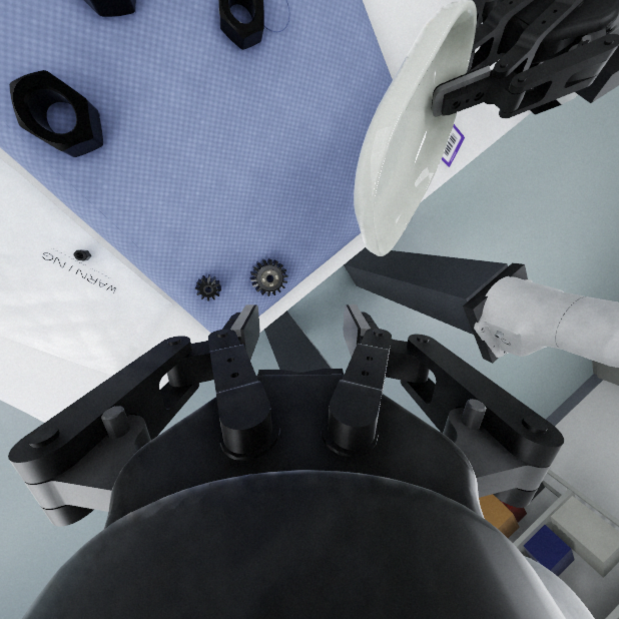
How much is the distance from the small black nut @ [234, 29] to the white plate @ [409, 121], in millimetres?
217 mm
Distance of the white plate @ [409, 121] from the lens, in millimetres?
193 mm
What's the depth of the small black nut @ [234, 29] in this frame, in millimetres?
252 mm
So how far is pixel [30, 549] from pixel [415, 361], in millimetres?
1997 mm
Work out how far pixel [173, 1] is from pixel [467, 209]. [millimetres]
1515 mm
